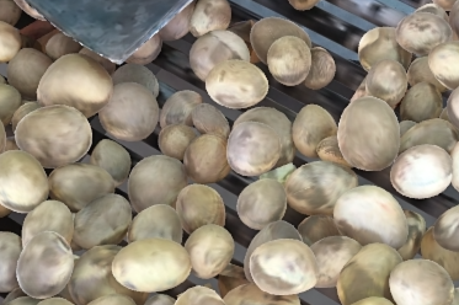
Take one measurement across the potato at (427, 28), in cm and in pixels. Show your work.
Real size: about 4.2 cm
Opposite edges: (398, 43), (445, 20)
Size in pixels = sqrt((445 - 398)^2 + (43 - 20)^2) = 52 px
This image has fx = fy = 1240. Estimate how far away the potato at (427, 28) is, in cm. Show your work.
Depth = focal length * real size / size in pixels = 1240 * 4.2 / 52 = 100.2 cm
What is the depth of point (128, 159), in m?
0.93
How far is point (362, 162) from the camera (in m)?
0.87
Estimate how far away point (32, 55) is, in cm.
95.5
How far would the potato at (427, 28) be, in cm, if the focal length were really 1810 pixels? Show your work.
Depth = focal length * real size / size in pixels = 1810 * 4.2 / 52 = 146.2 cm
